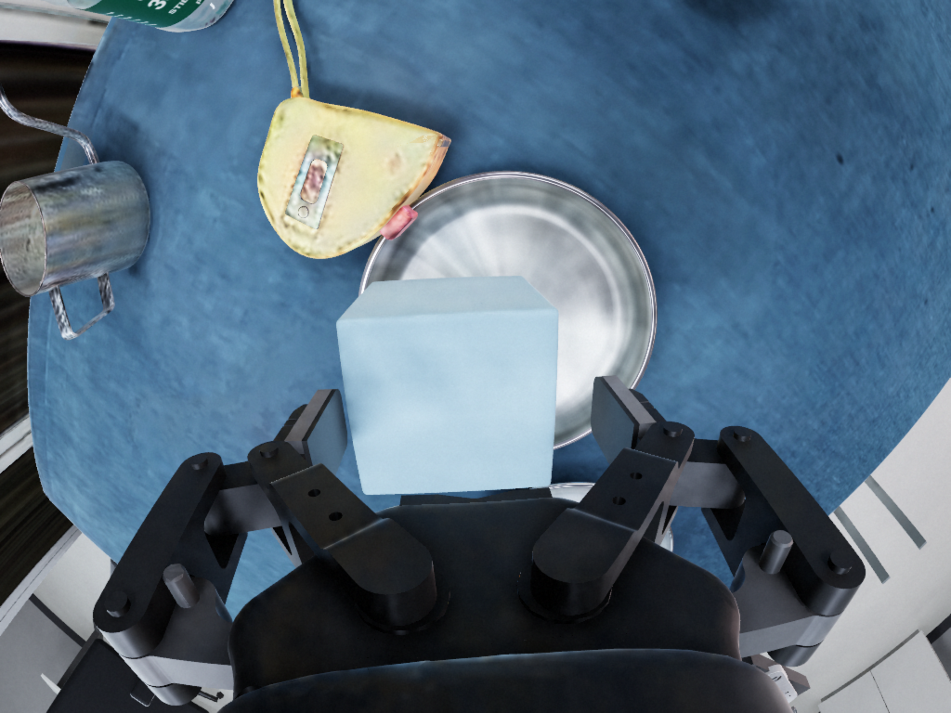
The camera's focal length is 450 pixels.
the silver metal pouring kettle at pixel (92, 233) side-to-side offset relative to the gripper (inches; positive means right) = -7.5
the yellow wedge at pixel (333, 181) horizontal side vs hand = left
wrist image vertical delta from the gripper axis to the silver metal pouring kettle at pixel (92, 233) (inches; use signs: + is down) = -2.8
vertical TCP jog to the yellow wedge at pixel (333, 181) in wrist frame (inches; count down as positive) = -3.0
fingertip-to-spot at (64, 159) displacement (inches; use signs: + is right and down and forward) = -10.4, -5.0, 3.5
